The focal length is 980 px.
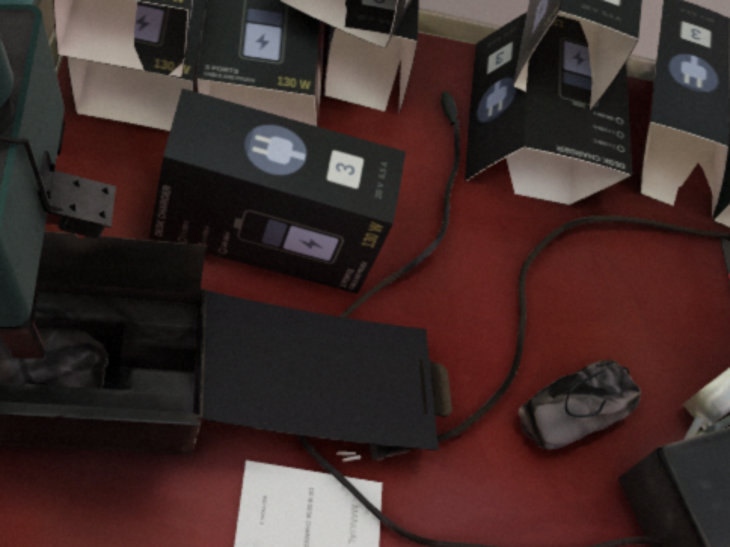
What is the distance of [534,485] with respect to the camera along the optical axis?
771mm

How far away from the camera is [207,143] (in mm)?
734

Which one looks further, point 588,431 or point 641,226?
point 641,226

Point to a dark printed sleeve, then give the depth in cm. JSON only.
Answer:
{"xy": [210, 187], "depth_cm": 73.7}

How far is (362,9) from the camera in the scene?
863 mm

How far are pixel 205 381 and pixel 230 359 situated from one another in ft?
0.09

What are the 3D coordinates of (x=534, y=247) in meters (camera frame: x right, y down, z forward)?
(0.151, -0.023, 0.887)

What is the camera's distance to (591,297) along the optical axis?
88.3 cm

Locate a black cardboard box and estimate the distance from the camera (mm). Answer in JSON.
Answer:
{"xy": [169, 341], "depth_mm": 696}

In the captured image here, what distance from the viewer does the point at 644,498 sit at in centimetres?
76.1

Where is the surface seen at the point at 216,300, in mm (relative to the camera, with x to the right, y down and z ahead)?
(-108, 20, 709)

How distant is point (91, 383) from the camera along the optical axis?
687mm

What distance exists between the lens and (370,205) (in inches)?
29.49

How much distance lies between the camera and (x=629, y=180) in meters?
0.97

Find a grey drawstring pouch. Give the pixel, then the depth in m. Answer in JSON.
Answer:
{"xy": [590, 389], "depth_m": 0.792}

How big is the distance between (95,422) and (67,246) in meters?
0.12

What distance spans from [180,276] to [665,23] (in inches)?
22.05

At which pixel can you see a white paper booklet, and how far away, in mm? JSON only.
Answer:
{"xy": [305, 502], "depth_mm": 714}

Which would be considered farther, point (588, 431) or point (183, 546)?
point (588, 431)

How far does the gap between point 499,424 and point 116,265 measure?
0.33 m
